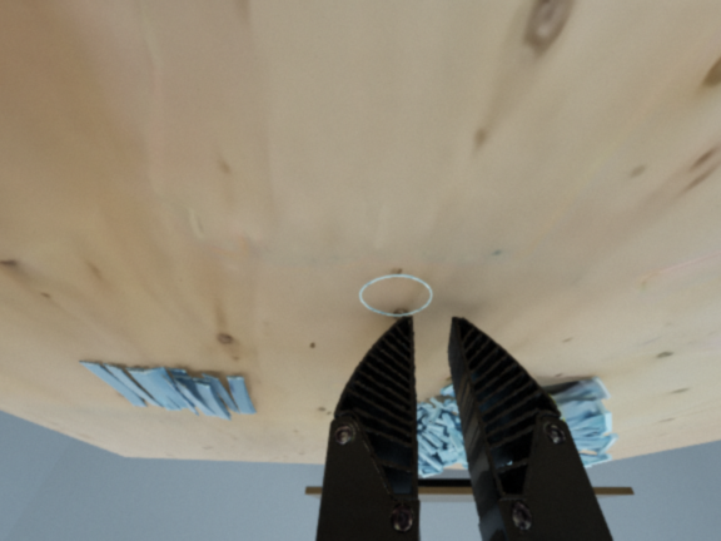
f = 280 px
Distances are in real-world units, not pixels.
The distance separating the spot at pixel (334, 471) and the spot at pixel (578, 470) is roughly 6.5 cm.
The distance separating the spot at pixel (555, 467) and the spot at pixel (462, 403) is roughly 3.5 cm.
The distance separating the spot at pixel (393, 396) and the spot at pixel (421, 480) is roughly 188.2 cm.
